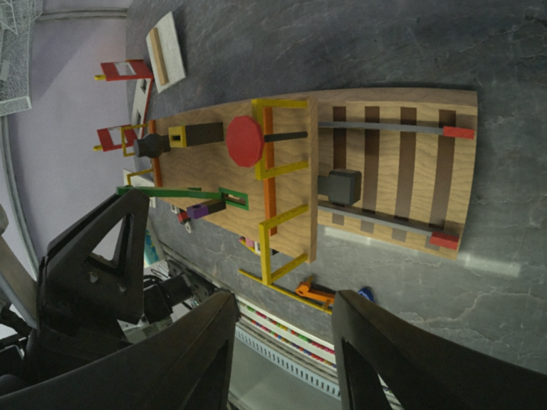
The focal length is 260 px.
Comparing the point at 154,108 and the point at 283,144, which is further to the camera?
the point at 154,108

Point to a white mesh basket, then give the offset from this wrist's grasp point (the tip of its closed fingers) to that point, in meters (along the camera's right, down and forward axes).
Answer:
(29, 104), offset (-0.605, -0.279, 0.325)

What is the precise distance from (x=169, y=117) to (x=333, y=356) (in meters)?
0.377

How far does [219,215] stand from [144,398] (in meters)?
0.220

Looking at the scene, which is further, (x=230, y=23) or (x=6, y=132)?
(x=6, y=132)

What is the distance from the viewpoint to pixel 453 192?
0.146 meters

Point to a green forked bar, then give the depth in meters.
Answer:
(148, 191), 0.158 meters

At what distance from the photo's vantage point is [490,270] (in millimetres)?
156

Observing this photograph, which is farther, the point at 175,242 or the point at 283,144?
the point at 175,242

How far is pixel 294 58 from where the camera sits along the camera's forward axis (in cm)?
23.4

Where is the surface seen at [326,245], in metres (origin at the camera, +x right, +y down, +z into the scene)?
(0.057, 0.044, 0.273)

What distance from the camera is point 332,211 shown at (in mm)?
213

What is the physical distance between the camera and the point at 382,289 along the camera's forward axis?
0.773ft

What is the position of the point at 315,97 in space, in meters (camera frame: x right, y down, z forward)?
(0.025, -0.064, 0.144)

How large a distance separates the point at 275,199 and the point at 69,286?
0.477ft

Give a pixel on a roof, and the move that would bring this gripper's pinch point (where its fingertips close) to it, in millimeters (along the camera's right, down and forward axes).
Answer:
(164,54), offset (-195, -297, 298)

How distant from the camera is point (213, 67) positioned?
0.324 m

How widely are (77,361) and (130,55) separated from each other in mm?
724

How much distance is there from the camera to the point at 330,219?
0.738ft

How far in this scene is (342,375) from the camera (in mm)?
59
